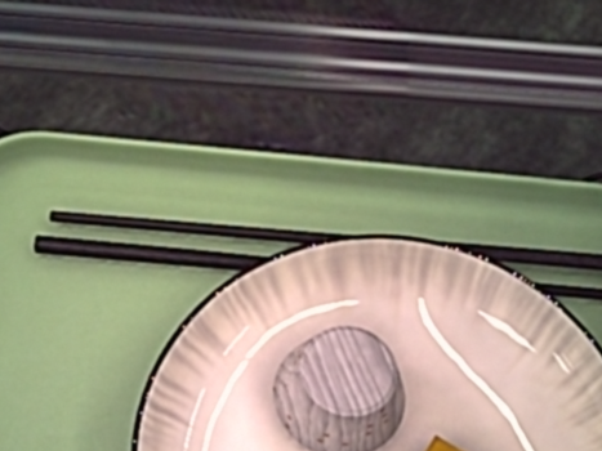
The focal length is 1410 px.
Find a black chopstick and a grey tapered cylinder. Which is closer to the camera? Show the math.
Black chopstick: at (152, 223), depth ≈ 55.5 cm
Grey tapered cylinder: at (331, 411), depth ≈ 49.1 cm
Comparison: 49.1 < 55.5
Closer to the camera: grey tapered cylinder
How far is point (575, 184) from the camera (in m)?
0.566
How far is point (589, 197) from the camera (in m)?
0.570
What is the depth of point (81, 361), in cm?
53.3
